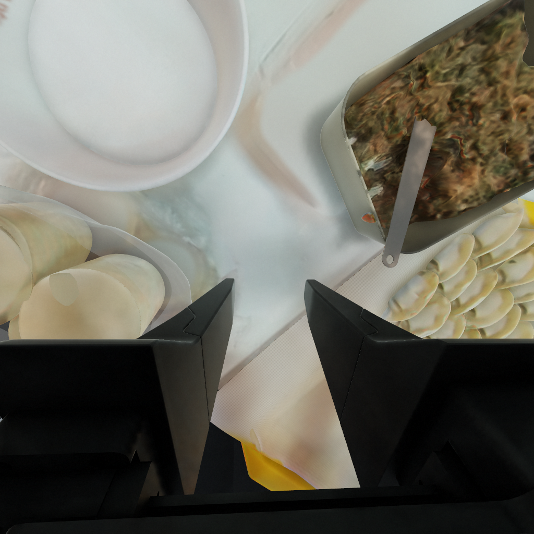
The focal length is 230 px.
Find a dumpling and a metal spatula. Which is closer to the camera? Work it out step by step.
Dumpling: at (451, 252), depth ≈ 22.5 cm
Metal spatula: at (410, 192), depth ≈ 17.6 cm
Compare the depths: 17.6 < 22.5
Answer: metal spatula
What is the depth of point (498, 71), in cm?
16.0
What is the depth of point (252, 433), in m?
0.252
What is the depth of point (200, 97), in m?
0.154
